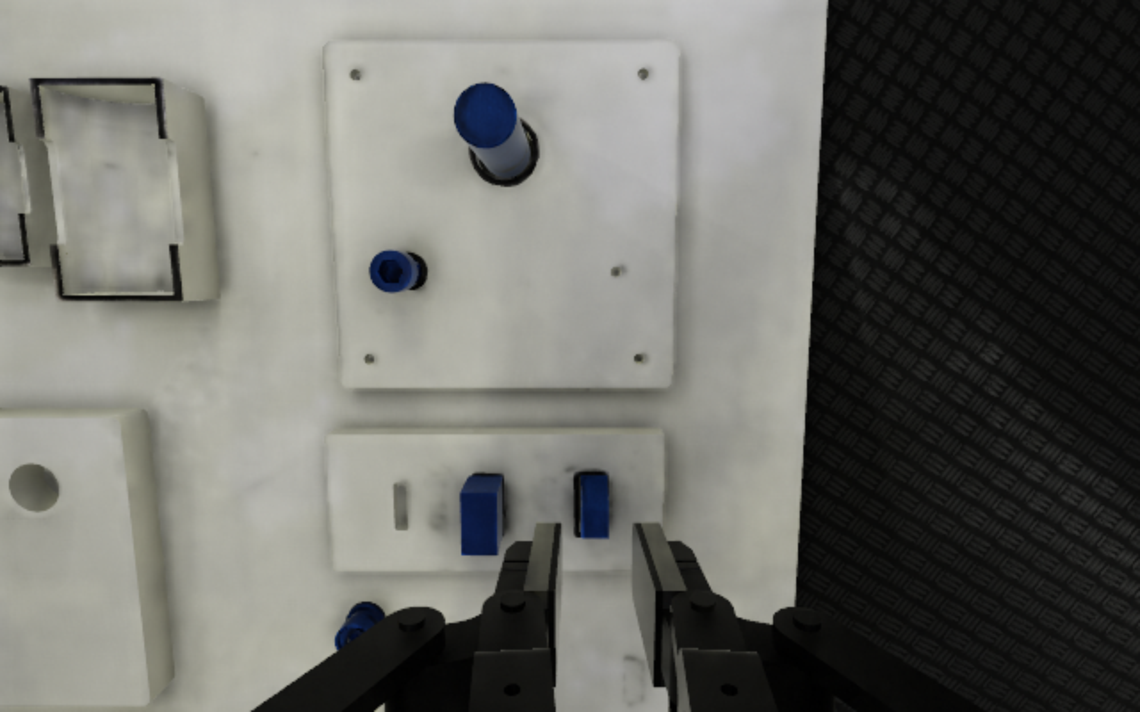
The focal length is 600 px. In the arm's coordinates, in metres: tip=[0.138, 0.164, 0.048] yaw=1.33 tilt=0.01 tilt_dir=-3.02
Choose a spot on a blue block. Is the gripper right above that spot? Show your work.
Blue block: at (595, 506)
Spot straight below the gripper: (593, 512)
Offset right in the picture ≈ 0.002 m
Offset up in the picture ≈ 0.001 m
Picture right, in the arm's axes = (cos(yaw), sin(yaw)) = (cos(1.33), sin(1.33)) = (0.238, 0.971)
Picture up, in the arm's axes = (-sin(yaw), cos(yaw)) = (-0.971, 0.238)
Move = offset right * picture right + offset up * picture up = 0.002 * (0.238, 0.971) + 0.001 * (-0.971, 0.238) = (0.000, 0.002) m
New position = tip + move = (0.138, 0.164) + (0.000, 0.002) = (0.138, 0.166) m
Distance to move = sqrt(0.000^2 + 0.002^2) = 0.002 m
Lined up (within 0.02 m)? 0.002 < 0.02, so yes
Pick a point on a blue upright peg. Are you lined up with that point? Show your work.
Blue upright peg: at (496, 113)
Spot straight below the gripper: (593, 512)
Offset right in the picture ≈ -0.025 m
Offset up in the picture ≈ 0.115 m
Picture right, in the arm's axes = (cos(yaw), sin(yaw)) = (cos(1.33), sin(1.33)) = (0.238, 0.971)
Picture up, in the arm's axes = (-sin(yaw), cos(yaw)) = (-0.971, 0.238)
Move = offset right * picture right + offset up * picture up = -0.025 * (0.238, 0.971) + 0.115 * (-0.971, 0.238) = (-0.118, 0.003) m
New position = tip + move = (0.138, 0.164) + (-0.118, 0.003) = (0.020, 0.167) m
Distance to move = sqrt((-0.118)^2 + 0.003^2) = 0.118 m
Lined up (within 0.02 m)? 0.118 >= 0.02, so no
